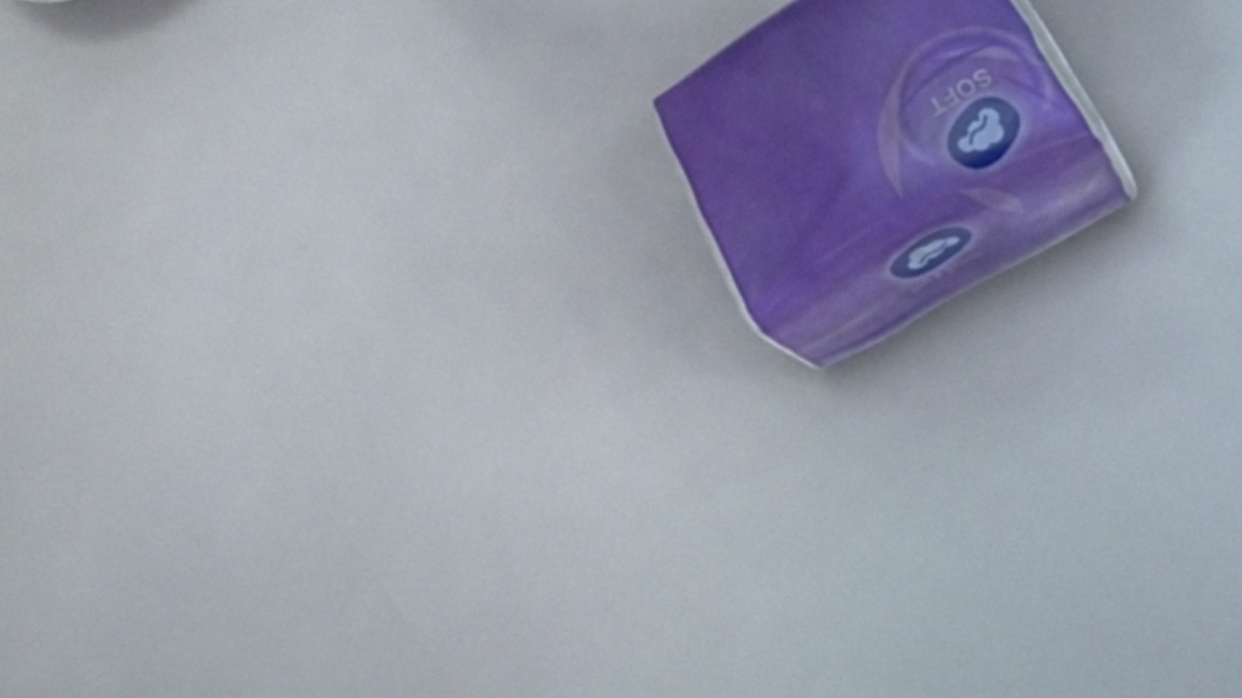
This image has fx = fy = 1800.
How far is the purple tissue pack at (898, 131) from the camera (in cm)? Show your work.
True size ≈ 12.5 cm
Endpoints: (706, 238), (1056, 44)
Apparent size = √((1056 − 706)² + (238 − 44)²) = 400 px
Distance from the camera = focal length × true size ÷ apparent size = 1800 × 12.5 ÷ 400 = 56.2 cm
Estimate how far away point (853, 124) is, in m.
0.570
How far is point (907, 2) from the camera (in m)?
0.573
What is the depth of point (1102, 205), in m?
0.575
